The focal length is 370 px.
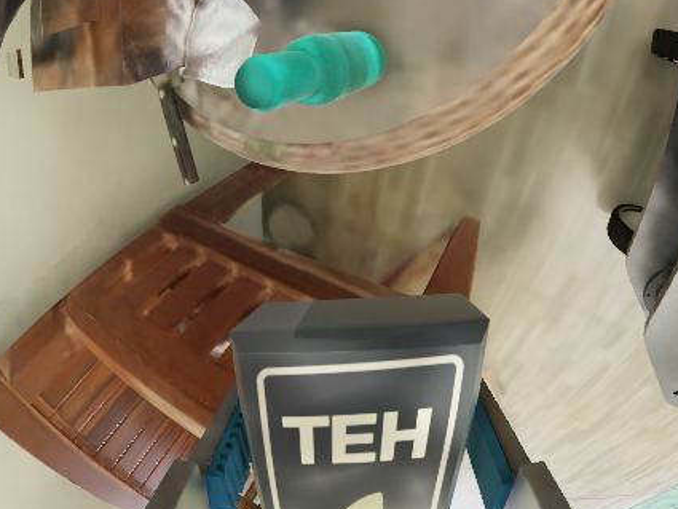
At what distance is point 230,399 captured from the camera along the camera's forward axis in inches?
3.84

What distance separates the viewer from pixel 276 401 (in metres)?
0.087

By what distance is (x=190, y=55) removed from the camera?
0.232 m

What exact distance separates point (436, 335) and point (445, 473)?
0.042m

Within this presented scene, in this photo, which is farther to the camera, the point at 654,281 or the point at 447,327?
the point at 654,281

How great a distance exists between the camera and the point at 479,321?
8.5cm

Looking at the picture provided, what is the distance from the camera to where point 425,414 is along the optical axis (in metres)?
0.085

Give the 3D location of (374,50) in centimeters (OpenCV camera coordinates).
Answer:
(2.2, -13.8, 22.0)

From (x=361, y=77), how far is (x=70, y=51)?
9.18 inches

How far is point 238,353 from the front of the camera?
0.285 ft

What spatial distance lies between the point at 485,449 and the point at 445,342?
0.030 meters

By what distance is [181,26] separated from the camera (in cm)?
21.5

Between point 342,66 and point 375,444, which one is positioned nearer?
point 375,444

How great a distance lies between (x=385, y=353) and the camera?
0.084m

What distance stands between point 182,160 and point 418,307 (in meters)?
0.350

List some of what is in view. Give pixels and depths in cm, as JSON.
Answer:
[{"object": "small black box", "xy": [383, 399], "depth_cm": 8.5}, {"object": "round wicker table", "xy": [490, 93], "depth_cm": 21.7}, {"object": "green bottle", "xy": [342, 74], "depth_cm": 18.7}]

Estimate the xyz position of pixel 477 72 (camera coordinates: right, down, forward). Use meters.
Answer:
(0.093, -0.125, 0.215)

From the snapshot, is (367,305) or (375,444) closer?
(375,444)
